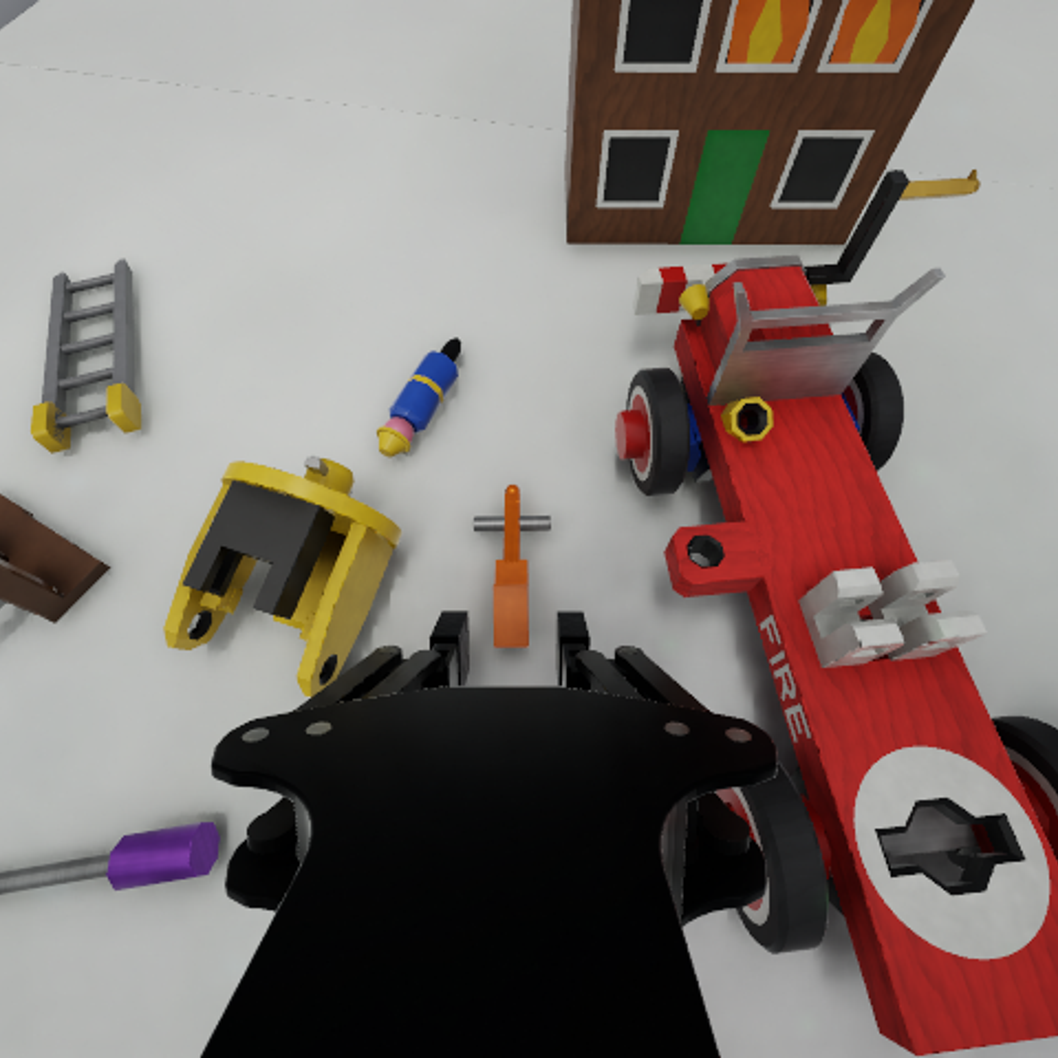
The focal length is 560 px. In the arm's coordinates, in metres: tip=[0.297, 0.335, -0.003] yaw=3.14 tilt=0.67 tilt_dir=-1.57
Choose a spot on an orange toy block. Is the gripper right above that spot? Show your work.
Orange toy block: at (514, 638)
Going straight down, the gripper lands at: (516, 674)
Gap right in the picture ≈ 0.000 m
Gap up in the picture ≈ 0.010 m
Picture right, in the arm's axes = (cos(yaw), sin(yaw)) = (cos(3.14), sin(3.14)) = (-1.000, 0.002)
Picture up, in the arm's axes = (-sin(yaw), cos(yaw)) = (-0.002, -1.000)
Move = gap right * picture right + gap up * picture up = 0.000 * (-1.000, 0.002) + 0.010 * (-0.002, -1.000) = (0.000, -0.010) m
New position = tip + move = (0.297, 0.335) + (0.000, -0.010) = (0.297, 0.325) m
Length of the move = sqrt(0.000^2 + (-0.010)^2) = 0.010 m
Lined up (within 0.02 m)? 0.010 < 0.02, so yes
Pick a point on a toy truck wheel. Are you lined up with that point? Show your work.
Toy truck wheel: at (666, 435)
Going straight down, the gripper lands at: (516, 674)
Gap right in the picture ≈ 0.052 m
Gap up in the picture ≈ 0.071 m
Picture right, in the arm's axes = (cos(yaw), sin(yaw)) = (cos(3.14), sin(3.14)) = (-1.000, 0.002)
Picture up, in the arm's axes = (-sin(yaw), cos(yaw)) = (-0.002, -1.000)
Move = gap right * picture right + gap up * picture up = 0.052 * (-1.000, 0.002) + 0.071 * (-0.002, -1.000) = (-0.052, -0.071) m
New position = tip + move = (0.297, 0.335) + (-0.052, -0.071) = (0.245, 0.264) m
Length of the move = sqrt((-0.052)^2 + (-0.071)^2) = 0.088 m
Lined up (within 0.02 m)? 0.088 >= 0.02, so no
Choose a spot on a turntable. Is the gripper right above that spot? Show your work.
Turntable: at (292, 527)
Going straight down, the gripper lands at: (516, 674)
Gap right in the picture ≈ -0.065 m
Gap up in the picture ≈ 0.031 m
Picture right, in the arm's axes = (cos(yaw), sin(yaw)) = (cos(3.14), sin(3.14)) = (-1.000, 0.002)
Picture up, in the arm's axes = (-sin(yaw), cos(yaw)) = (-0.002, -1.000)
Move = gap right * picture right + gap up * picture up = -0.065 * (-1.000, 0.002) + 0.031 * (-0.002, -1.000) = (0.065, -0.031) m
New position = tip + move = (0.297, 0.335) + (0.065, -0.031) = (0.362, 0.304) m
Length of the move = sqrt(0.065^2 + (-0.031)^2) = 0.072 m
Lined up (within 0.02 m)? 0.072 >= 0.02, so no
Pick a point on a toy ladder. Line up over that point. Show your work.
Toy ladder: at (51, 437)
Going straight down, the gripper lands at: (516, 674)
Gap right in the picture ≈ -0.193 m
Gap up in the picture ≈ 0.096 m
Picture right, in the arm's axes = (cos(yaw), sin(yaw)) = (cos(3.14), sin(3.14)) = (-1.000, 0.002)
Picture up, in the arm's axes = (-sin(yaw), cos(yaw)) = (-0.002, -1.000)
Move = gap right * picture right + gap up * picture up = -0.193 * (-1.000, 0.002) + 0.096 * (-0.002, -1.000) = (0.193, -0.096) m
New position = tip + move = (0.297, 0.335) + (0.193, -0.096) = (0.490, 0.239) m
Length of the move = sqrt(0.193^2 + (-0.096)^2) = 0.216 m
Lined up to begin with (within 0.02 m)? 0.216 >= 0.02, so no
